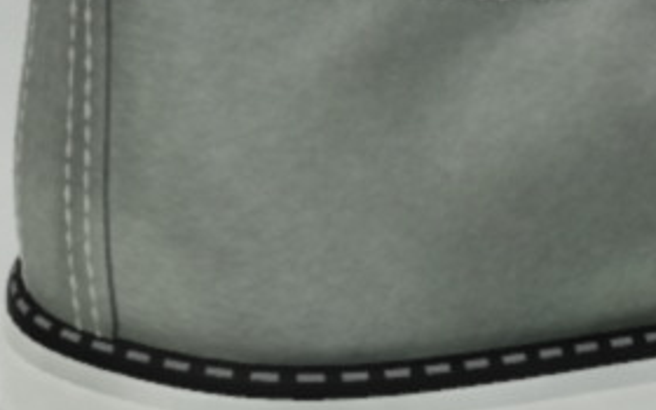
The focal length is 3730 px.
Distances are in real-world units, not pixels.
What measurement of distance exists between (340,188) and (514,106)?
0.021 m

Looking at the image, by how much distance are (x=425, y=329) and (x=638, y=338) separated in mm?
25

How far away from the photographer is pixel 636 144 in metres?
0.386

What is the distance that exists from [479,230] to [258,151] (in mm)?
25

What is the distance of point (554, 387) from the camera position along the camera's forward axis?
38.6 centimetres

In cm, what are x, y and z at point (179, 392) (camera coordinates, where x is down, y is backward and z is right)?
(1.9, -37.9, -1.5)

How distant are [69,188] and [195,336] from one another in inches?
0.78

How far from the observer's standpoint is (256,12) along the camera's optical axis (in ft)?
1.215

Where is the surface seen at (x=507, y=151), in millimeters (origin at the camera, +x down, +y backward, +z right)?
(-6, -381, 18)

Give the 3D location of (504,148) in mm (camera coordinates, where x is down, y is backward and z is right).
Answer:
(-6, -381, 18)

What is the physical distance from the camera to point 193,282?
0.376 metres

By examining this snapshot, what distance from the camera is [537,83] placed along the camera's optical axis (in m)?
0.382

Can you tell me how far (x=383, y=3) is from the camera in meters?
0.375

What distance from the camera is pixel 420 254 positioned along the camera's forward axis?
1.240ft

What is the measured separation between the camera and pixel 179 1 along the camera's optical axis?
36.9cm

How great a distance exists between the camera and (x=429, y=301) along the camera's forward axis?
37.9 cm

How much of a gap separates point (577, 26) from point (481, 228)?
23 millimetres
